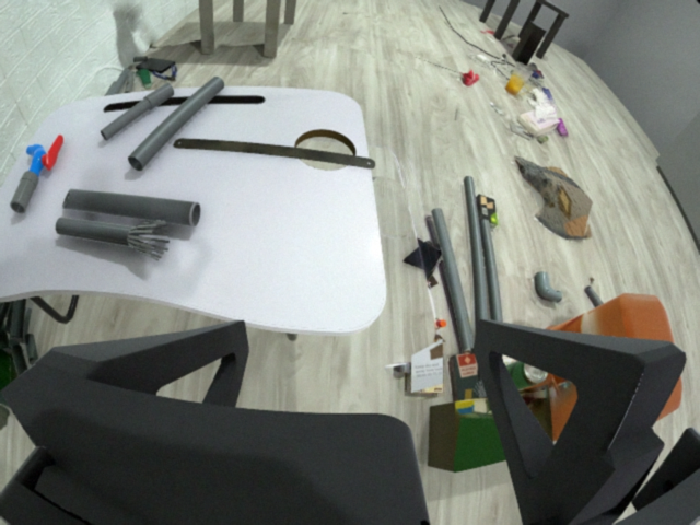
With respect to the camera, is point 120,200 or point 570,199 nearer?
point 120,200

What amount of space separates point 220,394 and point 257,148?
37.7cm

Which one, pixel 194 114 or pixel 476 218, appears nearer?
pixel 194 114

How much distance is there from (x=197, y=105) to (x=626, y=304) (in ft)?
2.413

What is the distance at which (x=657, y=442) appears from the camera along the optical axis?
0.039 metres

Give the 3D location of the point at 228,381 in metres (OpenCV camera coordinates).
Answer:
(-0.041, 0.040, 0.098)

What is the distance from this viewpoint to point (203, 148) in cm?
38.8

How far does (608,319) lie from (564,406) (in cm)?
17.8

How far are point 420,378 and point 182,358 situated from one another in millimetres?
559

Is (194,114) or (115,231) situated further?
(194,114)

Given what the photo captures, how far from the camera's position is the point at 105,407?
0.033m

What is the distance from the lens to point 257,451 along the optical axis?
0.103 feet

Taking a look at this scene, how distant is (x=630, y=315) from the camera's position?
1.177ft

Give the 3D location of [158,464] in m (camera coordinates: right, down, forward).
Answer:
(-0.023, 0.024, 0.028)

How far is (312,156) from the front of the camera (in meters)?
0.412

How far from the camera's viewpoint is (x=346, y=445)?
32 mm

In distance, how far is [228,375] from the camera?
9.9 cm
